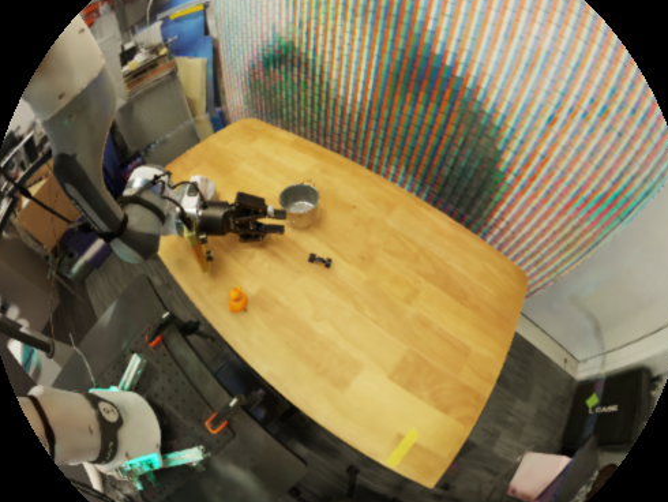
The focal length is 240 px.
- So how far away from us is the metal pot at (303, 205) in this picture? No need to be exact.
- 62cm from the camera.
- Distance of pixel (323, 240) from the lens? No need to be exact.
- About 57cm from the camera.
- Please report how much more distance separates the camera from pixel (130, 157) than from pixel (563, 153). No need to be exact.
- I'd say 75cm.
